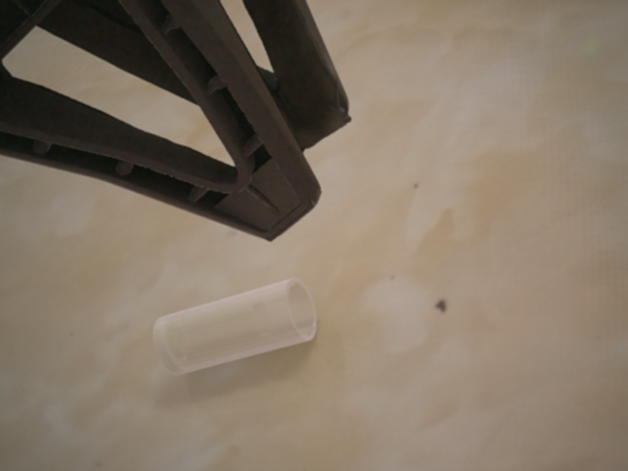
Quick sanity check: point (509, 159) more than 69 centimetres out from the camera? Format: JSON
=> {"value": false}
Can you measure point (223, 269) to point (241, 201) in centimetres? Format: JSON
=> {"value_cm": 13.5}
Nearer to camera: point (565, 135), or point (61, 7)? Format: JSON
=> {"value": "point (61, 7)"}
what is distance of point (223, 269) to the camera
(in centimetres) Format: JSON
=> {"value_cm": 47.9}
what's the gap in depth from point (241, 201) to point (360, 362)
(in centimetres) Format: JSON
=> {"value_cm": 8.6}
